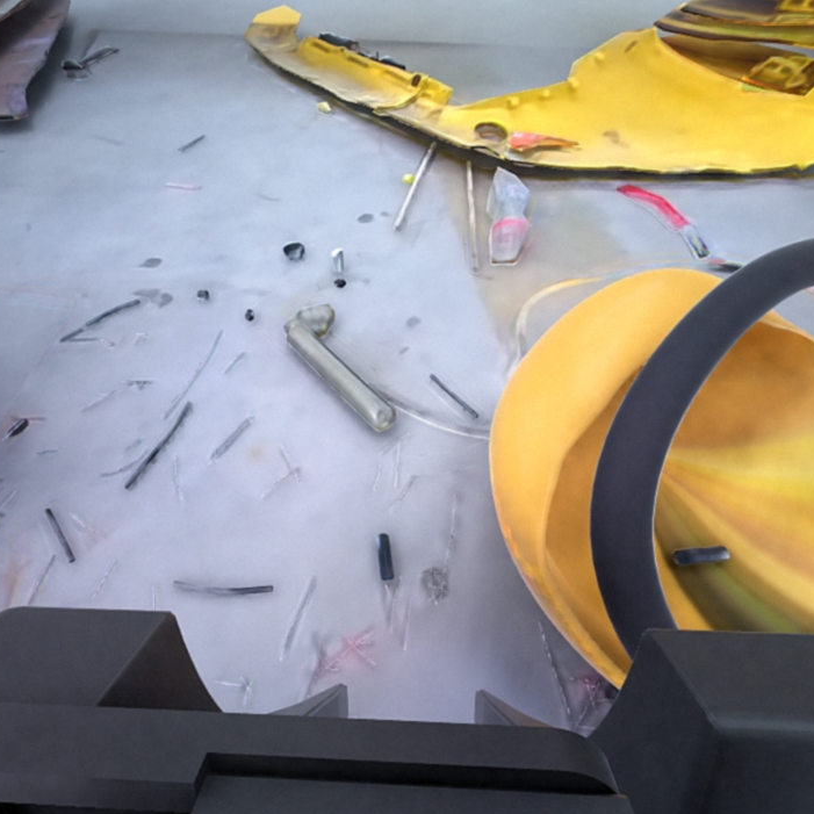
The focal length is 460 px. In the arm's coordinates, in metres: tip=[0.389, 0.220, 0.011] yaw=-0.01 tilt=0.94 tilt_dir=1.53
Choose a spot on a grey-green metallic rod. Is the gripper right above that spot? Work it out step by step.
Grey-green metallic rod: pixel (368, 403)
Going straight down, the gripper lands at: (402, 714)
Error right in the picture ≈ -0.028 m
Error up in the picture ≈ 0.178 m
Picture right, in the arm's axes = (cos(yaw), sin(yaw)) = (cos(-0.01), sin(-0.01)) = (1.000, -0.010)
Picture up, in the arm's axes = (-sin(yaw), cos(yaw)) = (0.010, 1.000)
Move = error right · picture right + error up · picture up = -0.028 · (1.000, -0.010) + 0.178 · (0.010, 1.000) = (-0.026, 0.178) m
Target = tip + move = (0.389, 0.220) + (-0.026, 0.178) = (0.363, 0.398) m
Length of the move = √((-0.026)² + 0.178²) = 0.180 m
Lined up (within 0.02 m)? 0.180 ≥ 0.02, so no
